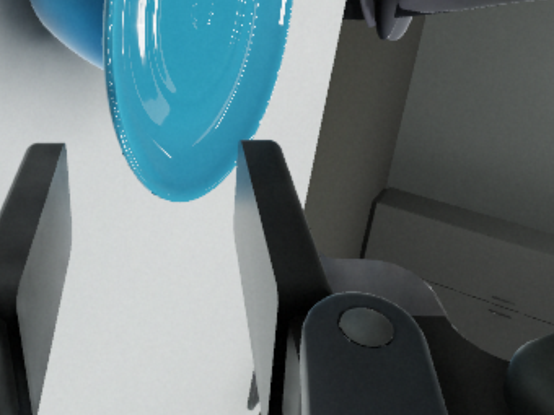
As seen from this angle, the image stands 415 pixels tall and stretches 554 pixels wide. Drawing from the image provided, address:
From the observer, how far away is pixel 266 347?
81 mm

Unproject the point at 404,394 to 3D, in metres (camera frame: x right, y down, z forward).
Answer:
(0.010, 0.015, 0.059)

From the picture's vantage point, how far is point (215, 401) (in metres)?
0.42

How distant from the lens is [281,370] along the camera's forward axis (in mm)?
78

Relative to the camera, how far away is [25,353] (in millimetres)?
72

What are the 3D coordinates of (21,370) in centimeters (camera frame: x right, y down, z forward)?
(-3.0, 1.9, 7.2)

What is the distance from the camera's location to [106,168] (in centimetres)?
21.4

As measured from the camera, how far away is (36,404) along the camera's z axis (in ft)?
0.26

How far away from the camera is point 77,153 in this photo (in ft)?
0.64

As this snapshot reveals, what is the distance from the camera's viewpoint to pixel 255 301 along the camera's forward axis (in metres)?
0.09

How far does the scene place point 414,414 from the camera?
0.06 meters

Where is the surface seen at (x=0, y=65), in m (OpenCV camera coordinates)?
(-0.073, -0.037, 0.151)
